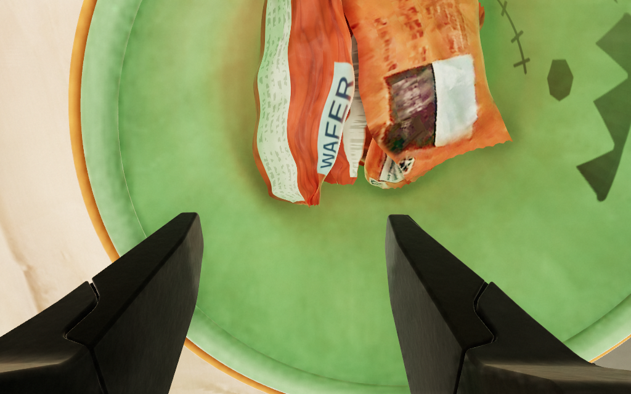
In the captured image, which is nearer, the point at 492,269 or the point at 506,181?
the point at 492,269

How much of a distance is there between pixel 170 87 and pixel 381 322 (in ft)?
0.34

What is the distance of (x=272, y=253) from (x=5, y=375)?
0.13 metres

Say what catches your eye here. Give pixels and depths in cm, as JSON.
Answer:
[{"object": "orange candy", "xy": [437, 48], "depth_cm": 17.4}, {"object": "red candy", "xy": [297, 63], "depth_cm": 16.8}]

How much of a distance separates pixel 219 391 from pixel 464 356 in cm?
31.1

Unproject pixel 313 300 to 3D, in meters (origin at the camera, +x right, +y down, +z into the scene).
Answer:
(-0.001, 0.037, 0.176)

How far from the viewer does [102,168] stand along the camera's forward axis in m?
0.12

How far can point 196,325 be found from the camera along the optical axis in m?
0.14

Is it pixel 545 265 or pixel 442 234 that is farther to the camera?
pixel 442 234

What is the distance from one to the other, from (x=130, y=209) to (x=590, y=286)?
13.5cm

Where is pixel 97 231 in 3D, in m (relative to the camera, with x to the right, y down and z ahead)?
(-0.058, 0.009, 0.131)

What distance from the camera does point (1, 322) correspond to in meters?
0.32

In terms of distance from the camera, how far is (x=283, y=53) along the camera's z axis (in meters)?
0.17

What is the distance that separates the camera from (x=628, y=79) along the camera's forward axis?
0.484ft

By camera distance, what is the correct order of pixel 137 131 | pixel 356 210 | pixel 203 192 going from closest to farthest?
pixel 137 131 < pixel 203 192 < pixel 356 210

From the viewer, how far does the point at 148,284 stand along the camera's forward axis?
8.8 centimetres

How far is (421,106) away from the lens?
0.18m

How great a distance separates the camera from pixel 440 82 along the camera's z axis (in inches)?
6.87
